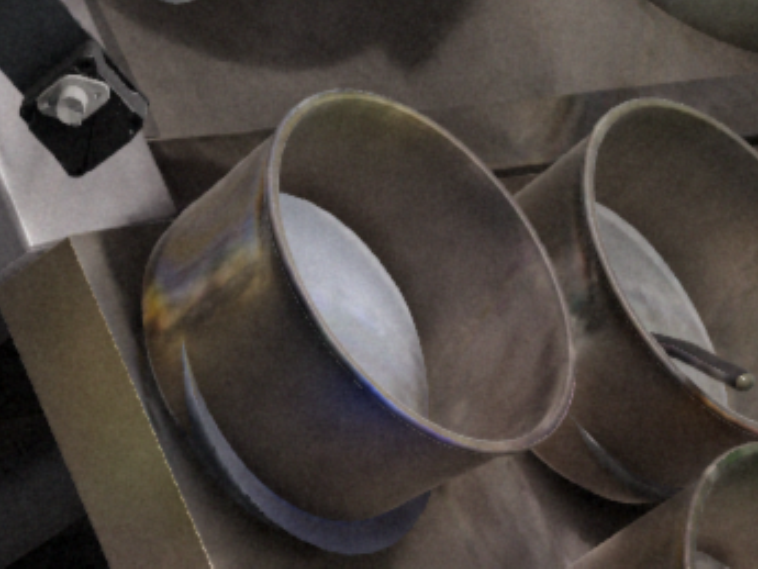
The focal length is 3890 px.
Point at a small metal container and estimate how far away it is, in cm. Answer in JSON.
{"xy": [271, 335], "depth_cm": 122.9}
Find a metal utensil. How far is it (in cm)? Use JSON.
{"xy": [726, 367], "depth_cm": 131.3}
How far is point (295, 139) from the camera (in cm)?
130.4
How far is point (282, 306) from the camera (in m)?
1.224
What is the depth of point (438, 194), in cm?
132.8
